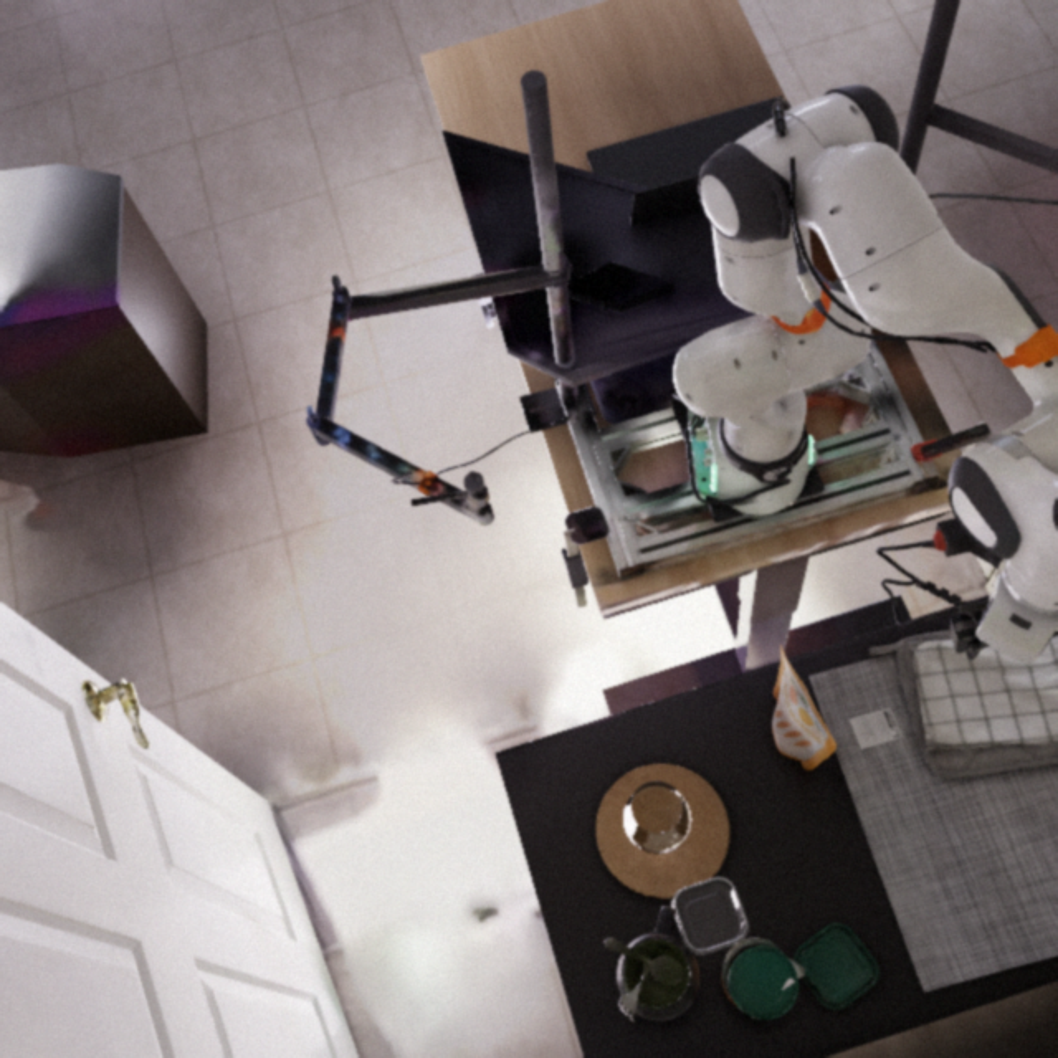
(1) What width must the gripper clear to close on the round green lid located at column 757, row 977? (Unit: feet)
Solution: About 0.3 feet.
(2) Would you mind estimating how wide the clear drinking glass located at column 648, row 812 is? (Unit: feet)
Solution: Approximately 0.3 feet.
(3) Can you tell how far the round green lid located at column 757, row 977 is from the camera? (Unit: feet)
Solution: About 5.1 feet.
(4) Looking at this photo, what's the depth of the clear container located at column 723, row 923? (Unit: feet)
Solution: I'd say 5.4 feet.
